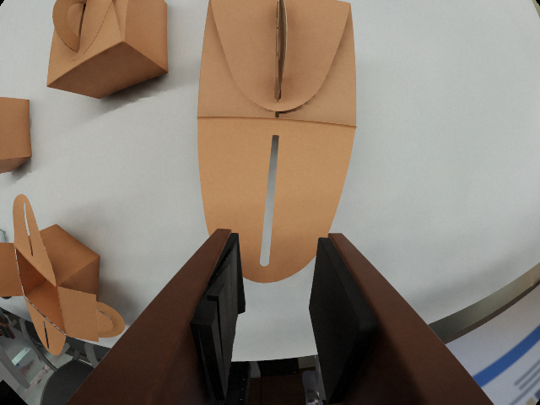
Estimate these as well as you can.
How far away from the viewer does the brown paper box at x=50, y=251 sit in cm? 18 cm
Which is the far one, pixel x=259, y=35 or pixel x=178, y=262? Pixel x=178, y=262
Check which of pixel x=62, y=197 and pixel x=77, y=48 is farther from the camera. Pixel x=62, y=197
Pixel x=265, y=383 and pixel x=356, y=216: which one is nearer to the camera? Pixel x=356, y=216
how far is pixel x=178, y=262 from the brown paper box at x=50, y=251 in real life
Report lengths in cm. 17 cm
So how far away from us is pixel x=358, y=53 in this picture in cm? 19 cm
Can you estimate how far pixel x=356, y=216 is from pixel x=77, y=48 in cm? 30 cm
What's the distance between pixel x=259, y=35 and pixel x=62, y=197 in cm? 31 cm
